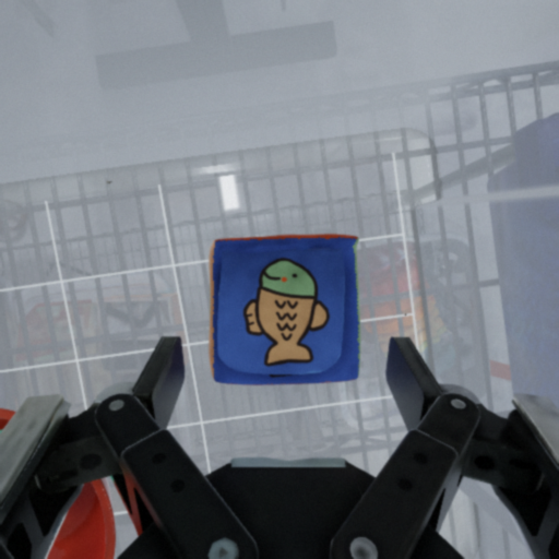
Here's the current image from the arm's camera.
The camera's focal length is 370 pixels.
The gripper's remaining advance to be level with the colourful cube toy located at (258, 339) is 1.3 centimetres.
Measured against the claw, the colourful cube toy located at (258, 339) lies left.
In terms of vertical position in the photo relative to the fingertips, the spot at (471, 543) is further down.
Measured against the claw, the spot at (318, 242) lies right.
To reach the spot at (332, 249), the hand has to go right.
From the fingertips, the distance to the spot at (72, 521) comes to 24.7 centimetres.
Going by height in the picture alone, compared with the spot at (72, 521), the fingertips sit higher.
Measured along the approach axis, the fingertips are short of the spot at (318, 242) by 3.9 centimetres.
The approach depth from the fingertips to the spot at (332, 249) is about 3.7 centimetres.
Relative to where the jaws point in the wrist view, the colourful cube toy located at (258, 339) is 0.8 centimetres down.
